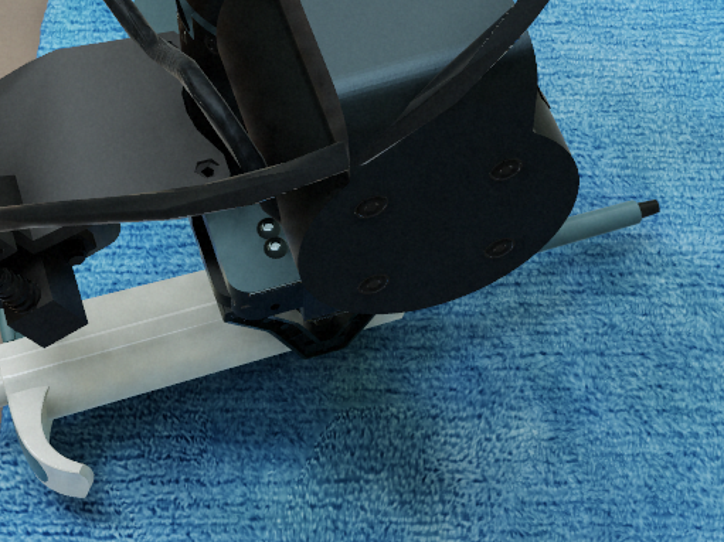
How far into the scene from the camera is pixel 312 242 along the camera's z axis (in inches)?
12.54

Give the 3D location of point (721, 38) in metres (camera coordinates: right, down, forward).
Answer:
(0.125, -0.081, 0.597)

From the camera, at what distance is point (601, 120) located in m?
0.580

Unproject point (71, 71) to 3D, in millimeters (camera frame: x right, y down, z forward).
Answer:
(-74, -51, 440)

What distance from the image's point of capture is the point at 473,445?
1.715 feet

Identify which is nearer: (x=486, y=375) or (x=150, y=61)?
(x=150, y=61)

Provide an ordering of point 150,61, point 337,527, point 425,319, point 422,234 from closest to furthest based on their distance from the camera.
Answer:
point 422,234, point 150,61, point 337,527, point 425,319

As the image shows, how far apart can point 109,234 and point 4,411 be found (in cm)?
10.7

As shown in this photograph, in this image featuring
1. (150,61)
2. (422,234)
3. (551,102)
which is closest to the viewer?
(422,234)

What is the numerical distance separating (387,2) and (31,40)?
322 millimetres

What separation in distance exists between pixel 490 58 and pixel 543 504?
0.819 feet

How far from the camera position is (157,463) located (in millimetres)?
520

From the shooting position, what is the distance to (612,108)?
1.912 ft

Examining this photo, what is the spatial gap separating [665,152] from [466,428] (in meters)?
0.122

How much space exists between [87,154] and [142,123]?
16 mm

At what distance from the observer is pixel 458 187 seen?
319 millimetres

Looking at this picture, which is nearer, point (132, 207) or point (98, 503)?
point (132, 207)

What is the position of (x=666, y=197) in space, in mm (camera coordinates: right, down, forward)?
(100, -24, 565)

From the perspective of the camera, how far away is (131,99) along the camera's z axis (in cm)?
43.4

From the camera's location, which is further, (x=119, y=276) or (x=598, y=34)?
(x=598, y=34)

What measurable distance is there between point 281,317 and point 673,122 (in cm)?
18.0

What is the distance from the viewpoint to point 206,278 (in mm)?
515

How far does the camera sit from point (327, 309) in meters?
0.432
